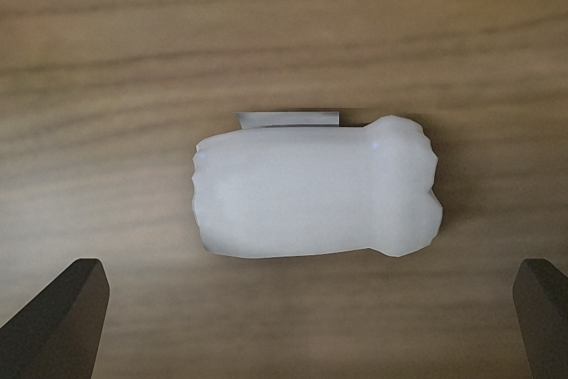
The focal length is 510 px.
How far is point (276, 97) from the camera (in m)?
0.14
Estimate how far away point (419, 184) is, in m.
0.11
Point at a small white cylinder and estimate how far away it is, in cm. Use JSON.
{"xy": [378, 198], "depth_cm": 11.3}
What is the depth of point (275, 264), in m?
0.14
